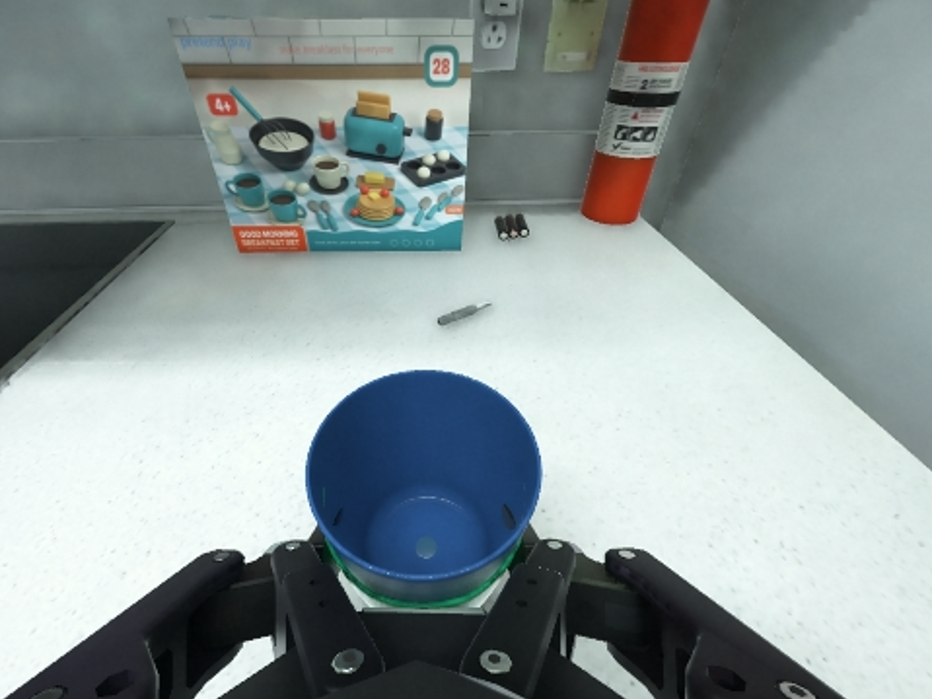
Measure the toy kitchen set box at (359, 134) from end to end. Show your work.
Real span ≈ 28.4 cm
Edge pixels: (202, 134), (468, 134)
Apparent span = 468 − 202 = 266 px
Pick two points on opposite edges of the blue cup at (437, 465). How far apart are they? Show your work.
Real span ≈ 7.8 cm
Edge pixels: (342, 561), (505, 398)
Apparent span = √((505 − 342)² + (561 − 398)²) = 231 px
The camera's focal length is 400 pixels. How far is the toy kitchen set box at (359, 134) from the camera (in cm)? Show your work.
Distance = focal length × real span / apparent span = 400 × 28.4 / 266 = 42.7 cm
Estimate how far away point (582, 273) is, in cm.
47.7
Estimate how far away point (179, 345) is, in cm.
37.6
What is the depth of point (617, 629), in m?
0.108
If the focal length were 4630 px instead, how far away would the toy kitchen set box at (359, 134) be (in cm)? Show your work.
Distance = focal length × real span / apparent span = 4630 × 28.4 / 266 = 494.3 cm
